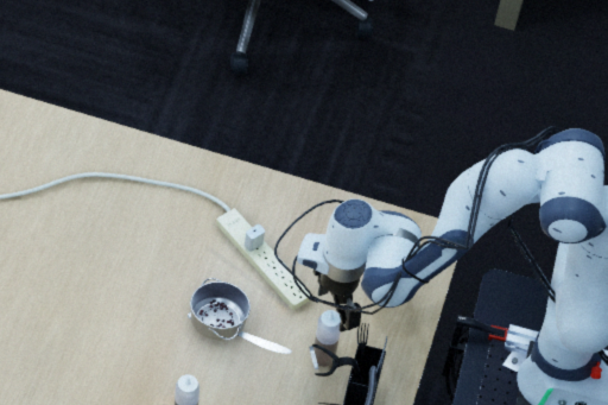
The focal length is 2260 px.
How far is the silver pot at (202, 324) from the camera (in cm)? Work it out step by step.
Physical size: about 12.6 cm
Edges: (209, 338), (227, 282)
Size in the image = sqrt((227 - 209)^2 + (338 - 282)^2) = 59 px
Distance from the camera = focal length * physical size / size in the image = 2260 * 12.6 / 59 = 482.6 cm
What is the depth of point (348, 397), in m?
4.52
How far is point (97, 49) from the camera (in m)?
5.98
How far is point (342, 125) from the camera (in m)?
5.90
